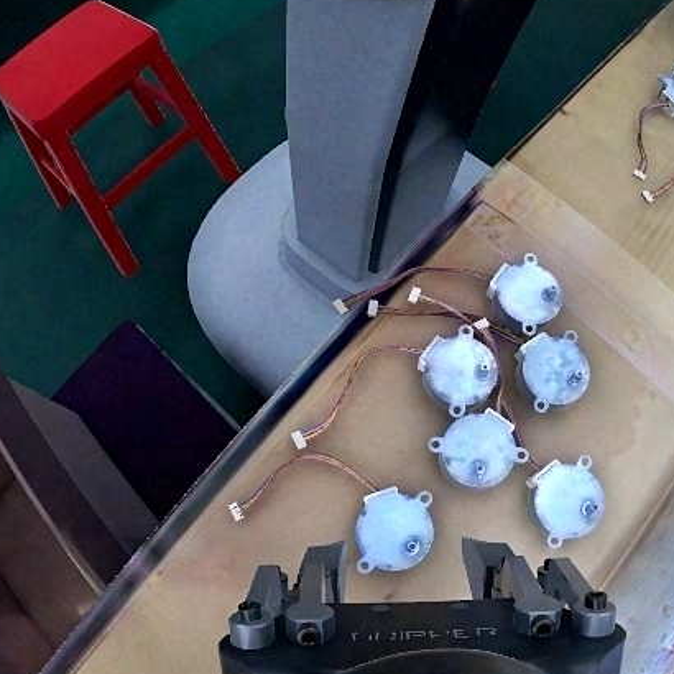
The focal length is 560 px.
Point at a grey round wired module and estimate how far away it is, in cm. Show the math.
Location: (390, 520)
Opposite edges: (392, 486), (396, 570)
Size in the image = sqrt((396 - 392)^2 + (570 - 486)^2) = 84 px
Physical size ≈ 4.0 cm
Depth = focal length * physical size / size in the image = 560 * 4.0 / 84 = 26.7 cm
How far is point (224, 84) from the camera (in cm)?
130.0
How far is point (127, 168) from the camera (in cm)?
122.2
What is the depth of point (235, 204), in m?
0.88
